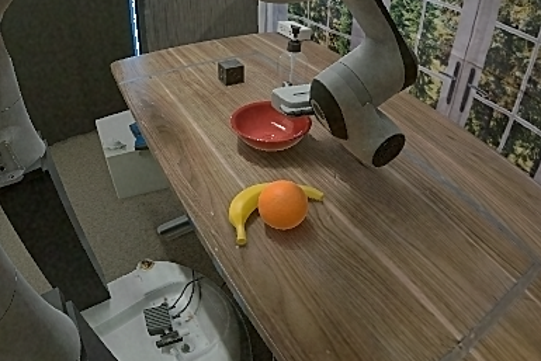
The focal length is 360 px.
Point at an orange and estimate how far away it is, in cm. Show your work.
Position in the image: (288, 200)
Edges: (258, 204), (307, 204)
Apparent size = 307 - 258 = 49 px
Physical size: about 7.3 cm
Distance from the camera = focal length * physical size / apparent size = 360 * 7.3 / 49 = 53.6 cm
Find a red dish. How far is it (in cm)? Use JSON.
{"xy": [259, 115], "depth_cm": 76.0}
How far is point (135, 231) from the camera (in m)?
1.622
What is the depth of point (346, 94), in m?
0.486
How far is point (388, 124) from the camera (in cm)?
53.4
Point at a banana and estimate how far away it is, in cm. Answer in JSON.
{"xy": [243, 204], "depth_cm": 55.8}
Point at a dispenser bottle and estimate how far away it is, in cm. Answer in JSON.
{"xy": [288, 63], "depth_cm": 73.5}
